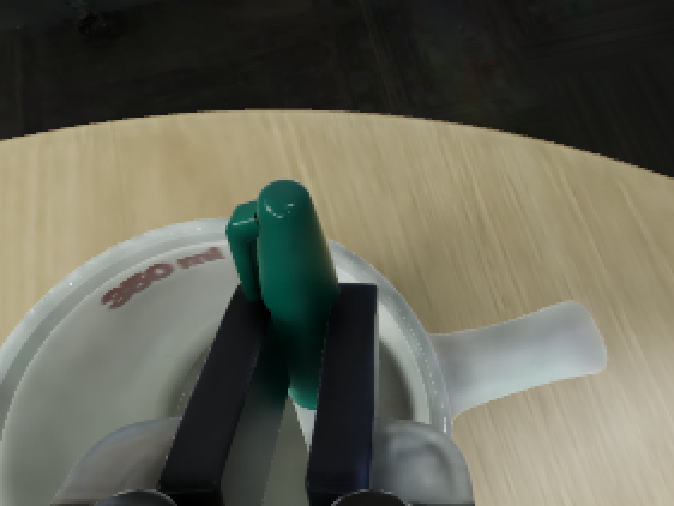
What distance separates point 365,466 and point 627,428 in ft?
0.563

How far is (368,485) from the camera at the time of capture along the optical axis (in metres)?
0.057

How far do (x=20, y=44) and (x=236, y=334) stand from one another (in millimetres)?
1414

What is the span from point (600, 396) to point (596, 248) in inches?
2.38

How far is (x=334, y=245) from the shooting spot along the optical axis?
10.5 centimetres

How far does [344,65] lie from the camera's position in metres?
1.135

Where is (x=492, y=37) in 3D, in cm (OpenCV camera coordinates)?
(37.4, -50.7, 112.7)

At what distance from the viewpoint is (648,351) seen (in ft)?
0.631

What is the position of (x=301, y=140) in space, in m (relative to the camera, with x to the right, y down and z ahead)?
(-0.013, -0.052, 0.231)

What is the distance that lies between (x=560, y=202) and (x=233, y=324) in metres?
0.179

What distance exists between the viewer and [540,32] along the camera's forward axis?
1.121m

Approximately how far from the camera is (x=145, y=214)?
0.225 m

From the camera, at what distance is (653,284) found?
0.200 meters

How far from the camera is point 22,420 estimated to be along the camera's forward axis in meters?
0.113

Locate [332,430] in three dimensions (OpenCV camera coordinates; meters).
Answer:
(0.000, 0.021, 0.063)

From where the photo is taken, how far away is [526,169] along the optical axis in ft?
0.717
